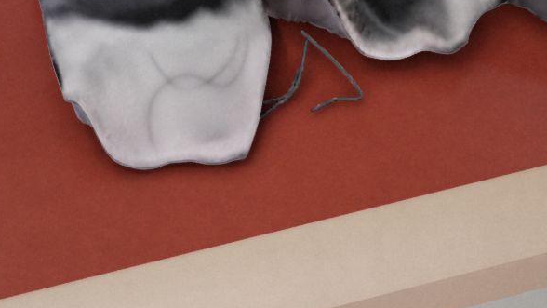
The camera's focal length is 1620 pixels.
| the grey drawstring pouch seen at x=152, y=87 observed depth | 92.4 centimetres |
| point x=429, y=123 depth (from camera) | 95.8 centimetres |
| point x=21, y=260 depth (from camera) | 89.9 centimetres |
